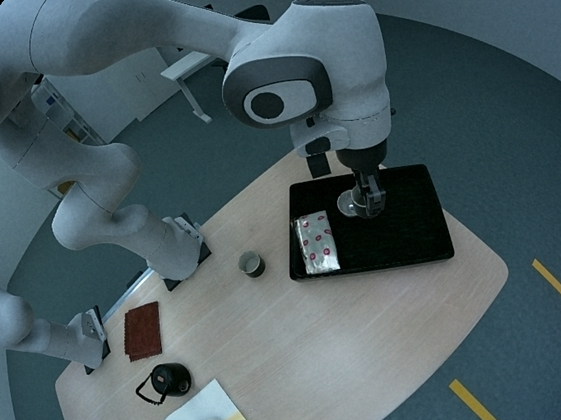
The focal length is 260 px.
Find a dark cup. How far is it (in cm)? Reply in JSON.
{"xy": [252, 264], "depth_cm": 64.2}
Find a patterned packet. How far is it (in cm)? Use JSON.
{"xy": [309, 230], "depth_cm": 59.2}
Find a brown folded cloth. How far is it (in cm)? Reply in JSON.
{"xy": [138, 338], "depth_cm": 62.9}
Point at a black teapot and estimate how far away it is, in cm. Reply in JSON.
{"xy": [174, 390], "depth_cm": 48.3}
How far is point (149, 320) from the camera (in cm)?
64.8
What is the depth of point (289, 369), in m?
0.51
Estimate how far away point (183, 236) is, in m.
0.64
